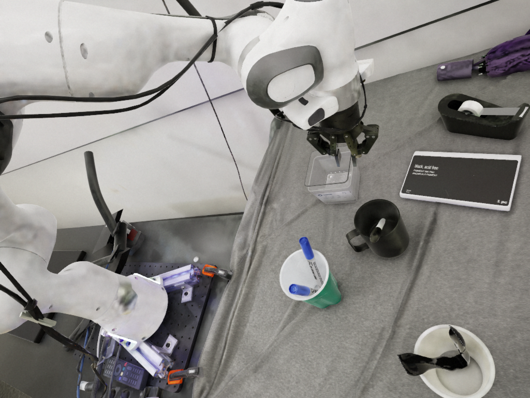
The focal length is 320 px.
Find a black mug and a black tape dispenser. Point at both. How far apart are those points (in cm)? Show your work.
Black mug: at (394, 237), depth ≈ 57.1 cm
Black tape dispenser: at (496, 127), depth ≈ 62.7 cm
Difference in the image plane ≈ 30.5 cm
Depth difference = 62.7 - 57.1 = 5.6 cm
Straight-line distance = √(difference in the image plane² + depth difference²) = √(30.5² + 5.6²) = 31.0 cm
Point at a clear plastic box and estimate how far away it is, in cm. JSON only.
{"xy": [342, 193], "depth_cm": 71.3}
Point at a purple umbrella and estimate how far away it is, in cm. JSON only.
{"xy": [518, 60], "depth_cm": 68.0}
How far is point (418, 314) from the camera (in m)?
0.563
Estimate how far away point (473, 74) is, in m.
0.764
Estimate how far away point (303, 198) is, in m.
0.837
